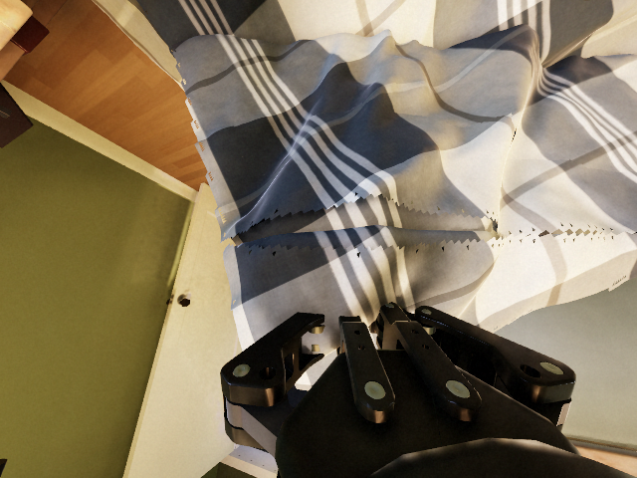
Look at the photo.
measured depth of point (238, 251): 139 millimeters
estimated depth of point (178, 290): 1359 millimeters
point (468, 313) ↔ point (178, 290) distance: 1597 millimeters
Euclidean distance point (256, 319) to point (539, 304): 234 millimeters
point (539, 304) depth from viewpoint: 180 millimeters
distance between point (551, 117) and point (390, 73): 177 millimeters
